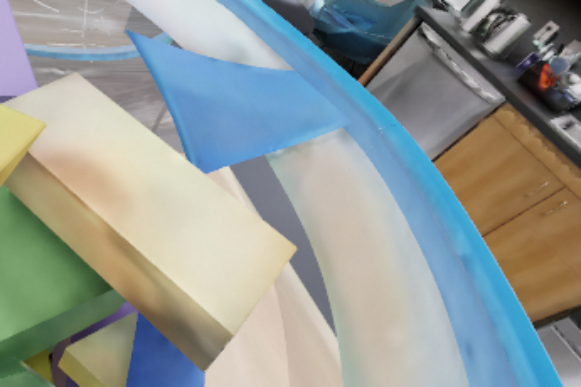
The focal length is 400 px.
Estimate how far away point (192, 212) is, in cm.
12.0
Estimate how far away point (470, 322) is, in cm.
7.4
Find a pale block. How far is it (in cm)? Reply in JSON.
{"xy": [140, 187], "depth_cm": 12.0}
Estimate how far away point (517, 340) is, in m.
0.063
